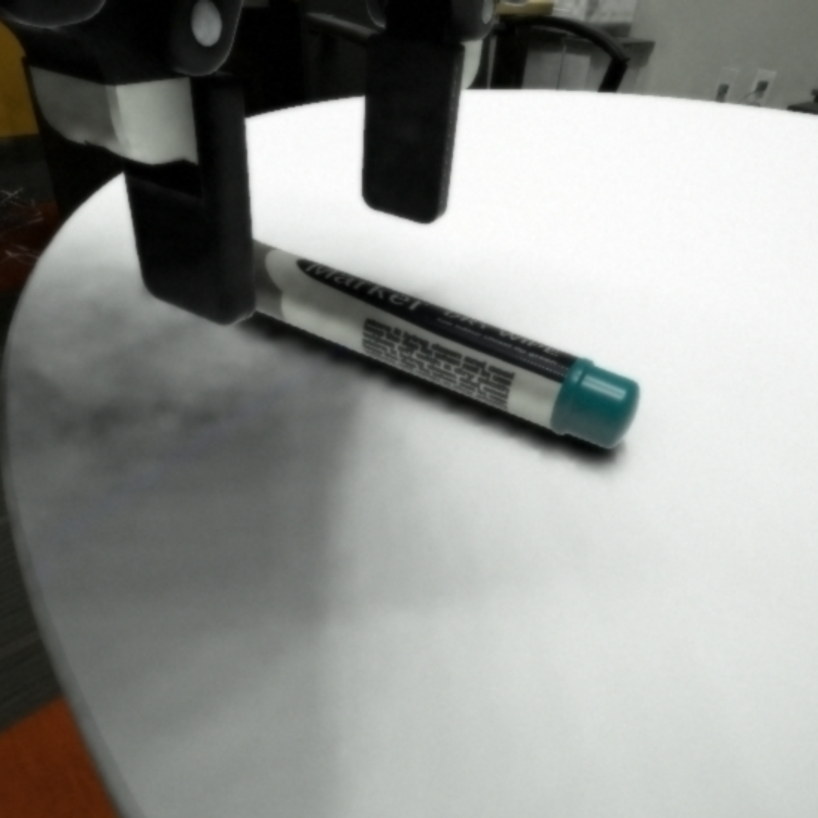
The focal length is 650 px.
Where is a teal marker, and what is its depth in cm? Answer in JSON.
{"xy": [373, 321], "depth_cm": 14.0}
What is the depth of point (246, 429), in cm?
12.8
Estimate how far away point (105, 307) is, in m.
0.162
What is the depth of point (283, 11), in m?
1.695
